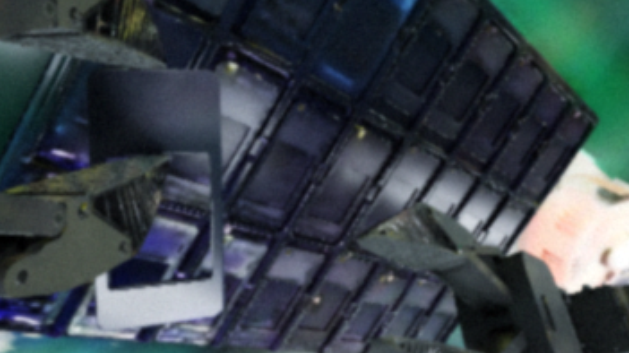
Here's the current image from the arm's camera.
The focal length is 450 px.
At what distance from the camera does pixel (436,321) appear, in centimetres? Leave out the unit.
59.9
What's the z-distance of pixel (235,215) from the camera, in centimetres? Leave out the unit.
36.2
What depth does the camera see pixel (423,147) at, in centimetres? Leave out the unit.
42.2
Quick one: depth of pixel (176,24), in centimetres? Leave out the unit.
27.2
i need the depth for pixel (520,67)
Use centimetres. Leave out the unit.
43.5
